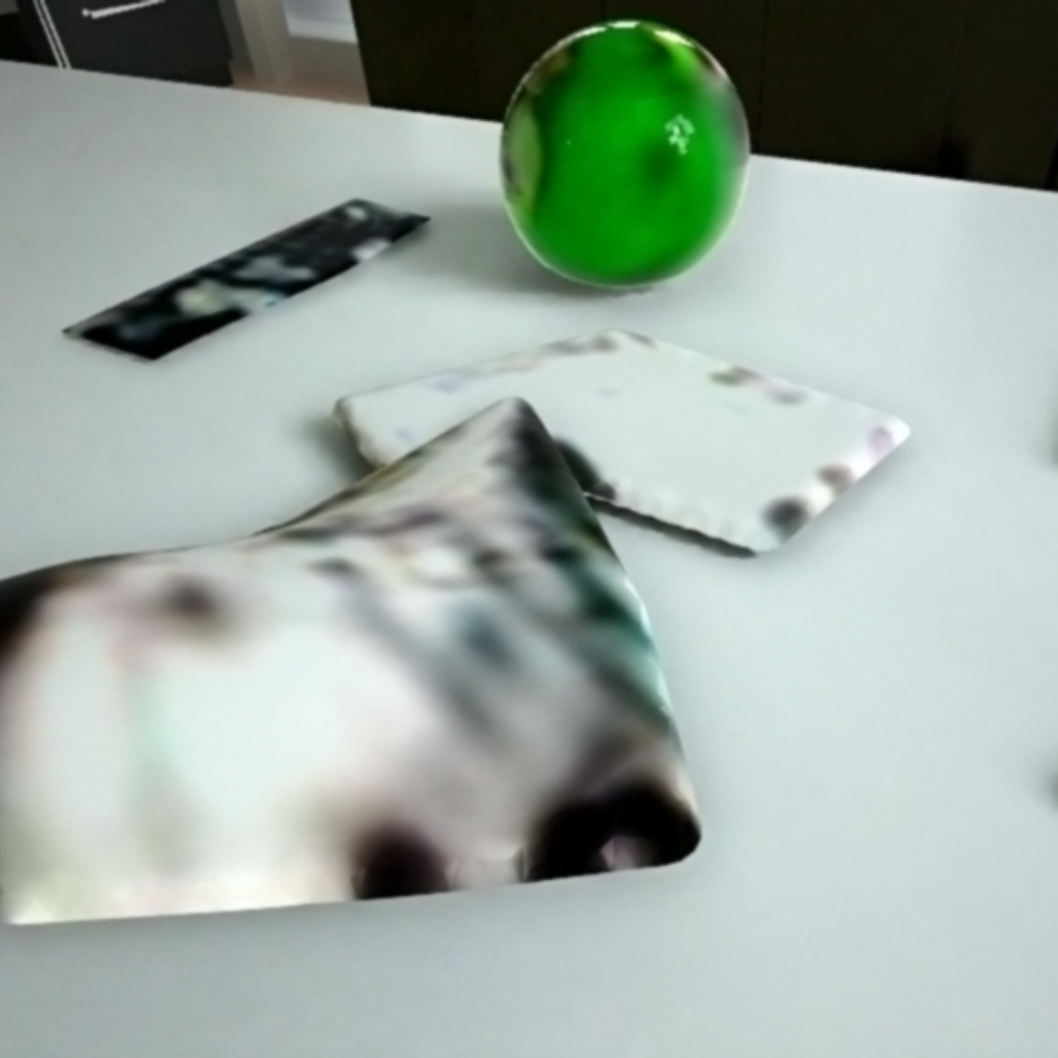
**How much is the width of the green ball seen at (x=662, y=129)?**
approximately 62 millimetres

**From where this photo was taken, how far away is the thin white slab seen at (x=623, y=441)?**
approximately 167 millimetres

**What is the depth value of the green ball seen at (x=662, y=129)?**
approximately 196 millimetres

